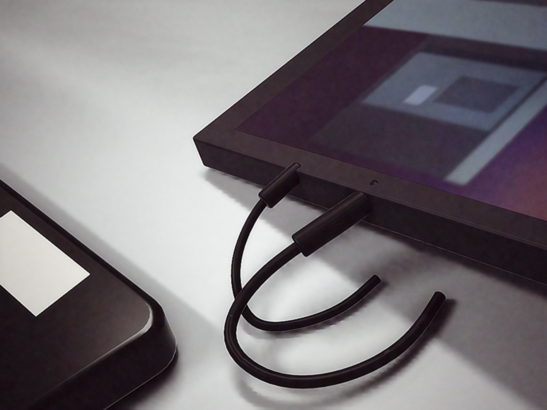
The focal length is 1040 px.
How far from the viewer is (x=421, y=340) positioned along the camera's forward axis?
338 mm

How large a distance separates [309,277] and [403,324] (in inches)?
1.59

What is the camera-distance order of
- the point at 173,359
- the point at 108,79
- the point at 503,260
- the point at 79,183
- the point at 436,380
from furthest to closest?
the point at 108,79
the point at 79,183
the point at 173,359
the point at 436,380
the point at 503,260

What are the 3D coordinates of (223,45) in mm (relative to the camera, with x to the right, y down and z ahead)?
(-23, -73, 476)

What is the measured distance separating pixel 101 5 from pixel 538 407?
310 mm

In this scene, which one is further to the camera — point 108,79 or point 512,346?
point 108,79

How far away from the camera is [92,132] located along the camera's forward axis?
0.448 m

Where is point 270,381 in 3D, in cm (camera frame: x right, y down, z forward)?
(-0.1, 5.5, 32.6)

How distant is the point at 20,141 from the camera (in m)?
0.452

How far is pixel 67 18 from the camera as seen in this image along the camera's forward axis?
1.694 ft

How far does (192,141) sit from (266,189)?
78mm

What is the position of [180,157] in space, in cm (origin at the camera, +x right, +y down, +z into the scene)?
(-3.8, -2.0, 42.5)

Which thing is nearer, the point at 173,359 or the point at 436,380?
the point at 436,380

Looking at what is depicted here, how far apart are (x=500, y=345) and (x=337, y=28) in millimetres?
167

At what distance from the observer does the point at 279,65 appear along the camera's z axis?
457 millimetres

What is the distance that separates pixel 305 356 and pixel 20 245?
112 mm

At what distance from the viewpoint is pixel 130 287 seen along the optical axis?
0.350 metres

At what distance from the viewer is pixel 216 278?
0.374 meters

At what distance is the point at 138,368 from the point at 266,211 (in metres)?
0.086

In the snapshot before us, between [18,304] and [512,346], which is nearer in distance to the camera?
[512,346]

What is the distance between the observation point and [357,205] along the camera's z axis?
0.338 m

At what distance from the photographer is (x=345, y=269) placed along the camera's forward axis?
0.366m

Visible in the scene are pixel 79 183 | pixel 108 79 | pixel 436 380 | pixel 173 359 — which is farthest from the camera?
pixel 108 79
